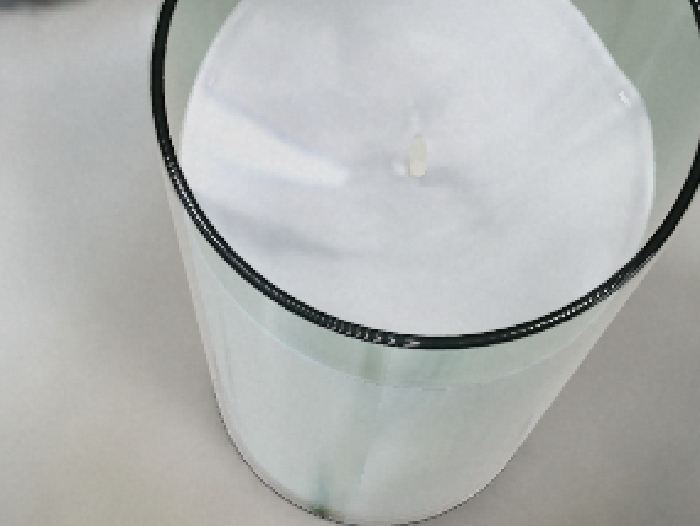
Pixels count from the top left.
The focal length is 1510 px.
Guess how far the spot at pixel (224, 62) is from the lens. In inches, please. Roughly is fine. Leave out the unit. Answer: 8
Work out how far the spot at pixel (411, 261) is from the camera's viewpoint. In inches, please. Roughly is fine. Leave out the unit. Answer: 8
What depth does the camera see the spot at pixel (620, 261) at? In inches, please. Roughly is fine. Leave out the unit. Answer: 8
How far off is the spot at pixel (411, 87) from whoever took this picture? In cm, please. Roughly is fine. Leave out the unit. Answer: 22
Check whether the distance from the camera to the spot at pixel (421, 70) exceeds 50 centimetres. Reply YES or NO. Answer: NO
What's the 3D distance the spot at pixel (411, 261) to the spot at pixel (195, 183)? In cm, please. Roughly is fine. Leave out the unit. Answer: 3
